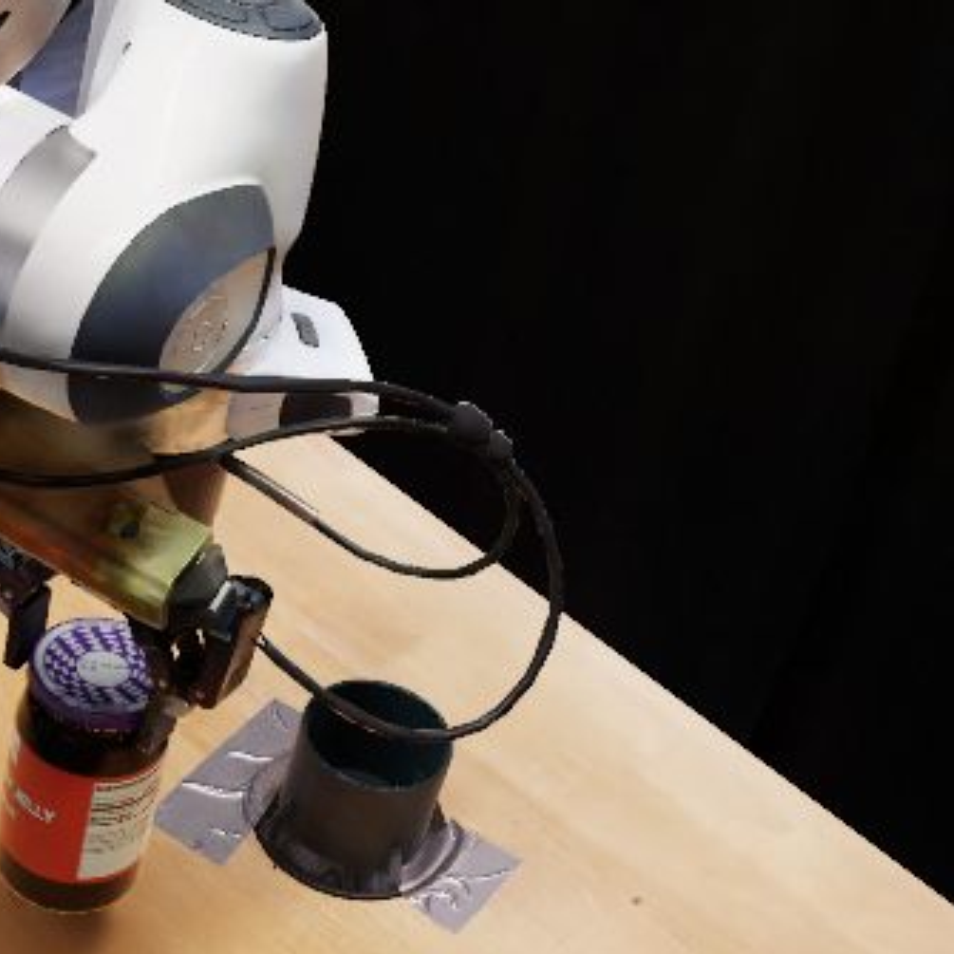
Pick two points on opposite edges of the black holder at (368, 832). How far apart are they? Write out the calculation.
Actual size ≈ 16.5 cm
Edge pixels: (202, 762), (501, 849)
Size in the image = √((501 − 202)² + (849 − 762)²) = 311 px
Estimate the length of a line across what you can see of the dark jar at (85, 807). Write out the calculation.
Actual size ≈ 7.1 cm
Edge pixels: (3, 789), (153, 822)
Size in the image = √((153 − 3)² + (822 − 789)²) = 154 px
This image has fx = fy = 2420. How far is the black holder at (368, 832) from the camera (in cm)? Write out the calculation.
Depth = focal length × actual size / size in the image = 2420 × 16.5 / 311 = 128.4 cm
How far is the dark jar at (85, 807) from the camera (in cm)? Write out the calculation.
Depth = focal length × actual size / size in the image = 2420 × 7.1 / 154 = 111.6 cm
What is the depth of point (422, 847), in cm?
126.1
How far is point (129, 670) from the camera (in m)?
1.086
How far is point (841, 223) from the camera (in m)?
1.468
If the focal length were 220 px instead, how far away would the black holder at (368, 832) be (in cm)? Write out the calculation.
Depth = focal length × actual size / size in the image = 220 × 16.5 / 311 = 11.7 cm
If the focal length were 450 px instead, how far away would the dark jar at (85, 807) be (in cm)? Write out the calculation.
Depth = focal length × actual size / size in the image = 450 × 7.1 / 154 = 20.7 cm
